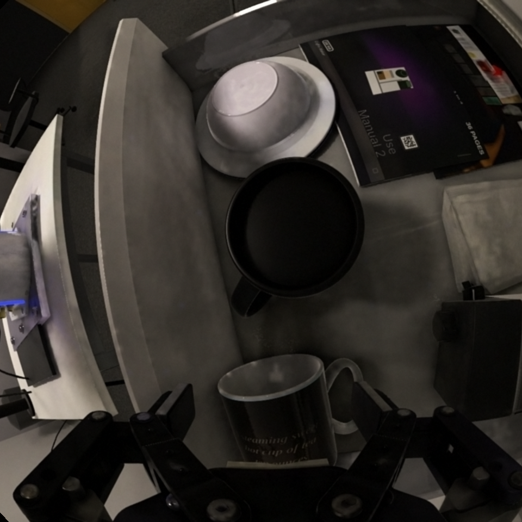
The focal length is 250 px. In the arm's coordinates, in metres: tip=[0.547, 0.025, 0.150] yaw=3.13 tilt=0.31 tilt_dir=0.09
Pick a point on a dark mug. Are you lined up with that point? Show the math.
Dark mug: at (280, 418)
Where the gripper would land: (303, 342)
Offset right in the picture ~ 0.000 m
Offset up in the picture ~ -0.032 m
Picture right, in the arm's axes = (cos(yaw), sin(yaw)) = (cos(3.13), sin(3.13)) = (-1.000, 0.012)
Picture up, in the arm's axes = (-sin(yaw), cos(yaw)) = (-0.012, -1.000)
Move = offset right * picture right + offset up * picture up = 0.000 * (-1.000, 0.012) + (-0.032) * (-0.012, -1.000) = (0.000, 0.032) m
Target = tip + move = (0.547, 0.025) + (0.000, 0.032) = (0.547, 0.057) m
Distance to move = sqrt(0.000**2 + 0.032**2) = 0.032 m
Lined up (within 0.02 m)? 0.032 >= 0.02, so no
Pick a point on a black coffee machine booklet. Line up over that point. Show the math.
Black coffee machine booklet: at (412, 101)
Where the gripper would land: (303, 342)
Offset right in the picture ~ 0.123 m
Offset up in the picture ~ 0.241 m
Picture right, in the arm's axes = (cos(yaw), sin(yaw)) = (cos(3.13), sin(3.13)) = (-1.000, 0.012)
Picture up, in the arm's axes = (-sin(yaw), cos(yaw)) = (-0.012, -1.000)
Move = offset right * picture right + offset up * picture up = 0.123 * (-1.000, 0.012) + 0.241 * (-0.012, -1.000) = (-0.126, -0.240) m
Target = tip + move = (0.547, 0.025) + (-0.126, -0.240) = (0.421, -0.215) m
Distance to move = sqrt((-0.126)**2 + (-0.240)**2) = 0.271 m
Already lined up (within 0.02 m)? 0.271 >= 0.02, so no
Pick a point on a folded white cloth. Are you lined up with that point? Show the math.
Folded white cloth: at (479, 234)
Where the gripper would land: (303, 342)
Offset right in the picture ~ 0.157 m
Offset up in the picture ~ 0.098 m
Picture right, in the arm's axes = (cos(yaw), sin(yaw)) = (cos(3.13), sin(3.13)) = (-1.000, 0.012)
Picture up, in the arm's axes = (-sin(yaw), cos(yaw)) = (-0.012, -1.000)
Move = offset right * picture right + offset up * picture up = 0.157 * (-1.000, 0.012) + 0.098 * (-0.012, -1.000) = (-0.158, -0.096) m
Target = tip + move = (0.547, 0.025) + (-0.158, -0.096) = (0.389, -0.071) m
Distance to move = sqrt((-0.158)**2 + (-0.096)**2) = 0.185 m
Lined up (within 0.02 m)? 0.185 >= 0.02, so no
